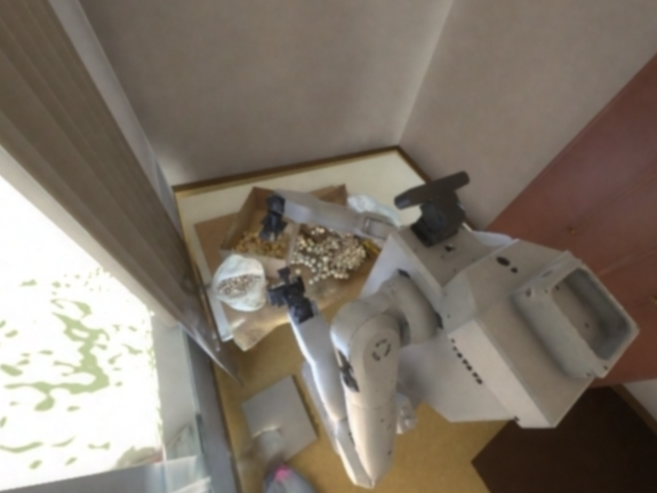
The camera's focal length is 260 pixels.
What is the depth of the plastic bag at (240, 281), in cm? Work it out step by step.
True span ~ 20.9 cm
Edge pixels: (234, 308), (247, 258)
Span in the image = sqrt((247 - 234)**2 + (308 - 258)**2) = 52 px
Distance = focal length * true span / span in the image = 260 * 20.9 / 52 = 104.5 cm
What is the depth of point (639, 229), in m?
1.201
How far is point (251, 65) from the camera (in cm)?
184.2
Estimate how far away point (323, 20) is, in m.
1.832
